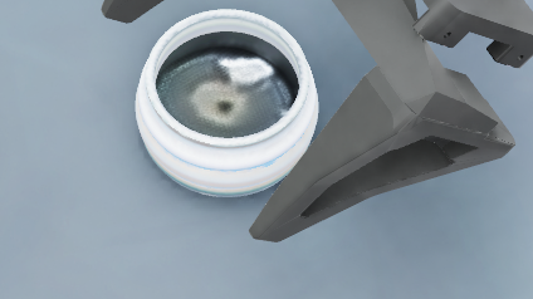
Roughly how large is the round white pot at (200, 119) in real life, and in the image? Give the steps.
Real size ≈ 6.6 cm
Edges: (226, 10), (226, 196)
Apparent size = 196 - 10 = 186 px
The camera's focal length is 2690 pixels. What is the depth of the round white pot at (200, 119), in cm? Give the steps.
Depth = focal length * real size / apparent size = 2690 * 6.6 / 186 = 95.5 cm
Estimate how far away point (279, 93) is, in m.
0.949
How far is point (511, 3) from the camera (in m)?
0.804
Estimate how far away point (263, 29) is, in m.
0.954
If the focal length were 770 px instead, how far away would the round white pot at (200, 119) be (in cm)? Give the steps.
Depth = focal length * real size / apparent size = 770 * 6.6 / 186 = 27.3 cm
